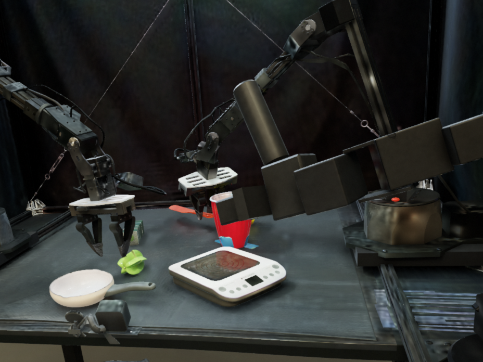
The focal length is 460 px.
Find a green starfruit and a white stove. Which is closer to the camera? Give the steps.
Green starfruit: at (127, 264), depth ≈ 93.0 cm
White stove: at (212, 270), depth ≈ 83.8 cm
Comparison: 83.8 < 93.0
Answer: white stove
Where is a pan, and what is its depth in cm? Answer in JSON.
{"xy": [102, 286], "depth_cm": 89.4}
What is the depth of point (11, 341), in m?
0.79
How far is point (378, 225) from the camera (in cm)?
84.3
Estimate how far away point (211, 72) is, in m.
1.29
